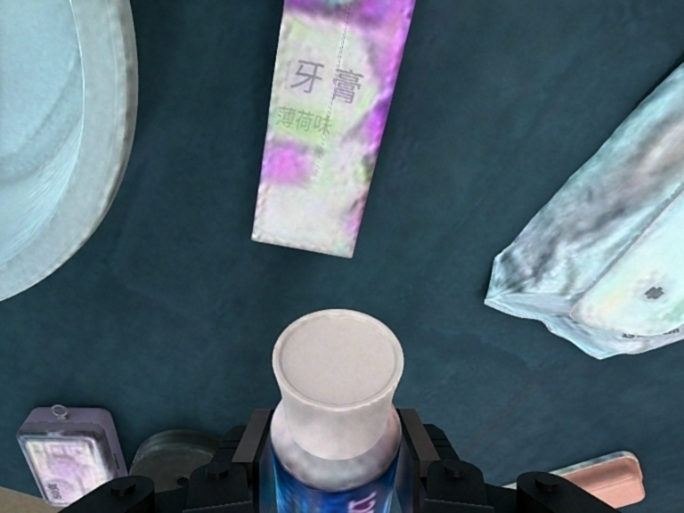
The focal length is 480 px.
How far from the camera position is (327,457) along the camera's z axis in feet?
0.379

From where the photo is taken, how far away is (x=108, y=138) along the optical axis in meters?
0.180

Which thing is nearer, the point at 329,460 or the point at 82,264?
the point at 329,460

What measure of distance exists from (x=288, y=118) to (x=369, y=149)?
4.1cm

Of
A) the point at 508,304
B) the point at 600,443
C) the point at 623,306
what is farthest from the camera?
the point at 600,443

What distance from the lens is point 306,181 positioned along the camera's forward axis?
0.780 feet

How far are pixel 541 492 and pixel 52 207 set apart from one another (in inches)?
8.02

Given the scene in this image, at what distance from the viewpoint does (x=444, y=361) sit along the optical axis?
35.5 centimetres

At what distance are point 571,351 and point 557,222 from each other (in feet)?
0.409

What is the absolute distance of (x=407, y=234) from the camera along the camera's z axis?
300 millimetres

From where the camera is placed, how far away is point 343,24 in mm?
202

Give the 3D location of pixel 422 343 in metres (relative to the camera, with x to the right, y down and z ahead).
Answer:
(0.058, 0.063, 0.345)

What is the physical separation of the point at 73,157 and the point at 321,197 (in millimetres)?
118

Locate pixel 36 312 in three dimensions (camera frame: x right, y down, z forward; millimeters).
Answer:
(-207, 38, 325)

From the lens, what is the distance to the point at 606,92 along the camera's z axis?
0.258 metres

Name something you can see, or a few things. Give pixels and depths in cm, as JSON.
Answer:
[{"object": "pale purple small box", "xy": [61, 473], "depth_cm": 37.2}, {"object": "purple white toothpaste box", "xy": [328, 51], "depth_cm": 20.8}]

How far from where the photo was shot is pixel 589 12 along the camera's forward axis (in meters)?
0.238

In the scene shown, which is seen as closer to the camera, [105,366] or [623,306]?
[623,306]
